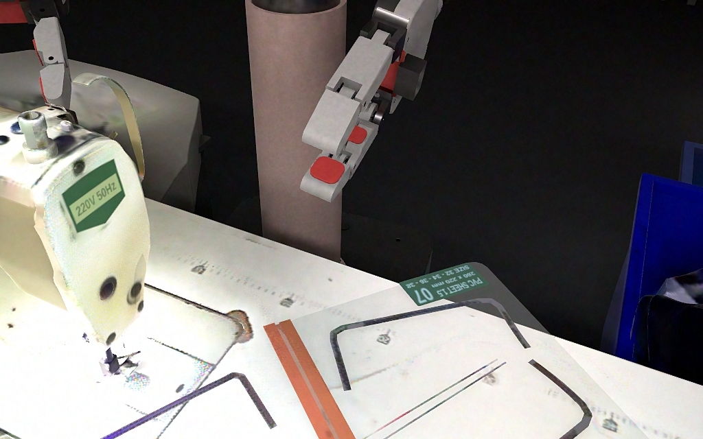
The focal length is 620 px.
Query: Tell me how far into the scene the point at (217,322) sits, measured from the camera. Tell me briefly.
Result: Maybe 577 millimeters.
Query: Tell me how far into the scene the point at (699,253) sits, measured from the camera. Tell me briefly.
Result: Maybe 1087 millimeters.
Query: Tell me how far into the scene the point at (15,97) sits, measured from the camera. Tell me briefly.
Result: Maybe 1388 millimeters.
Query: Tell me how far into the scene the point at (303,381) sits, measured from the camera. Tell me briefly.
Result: Maybe 525 millimeters.
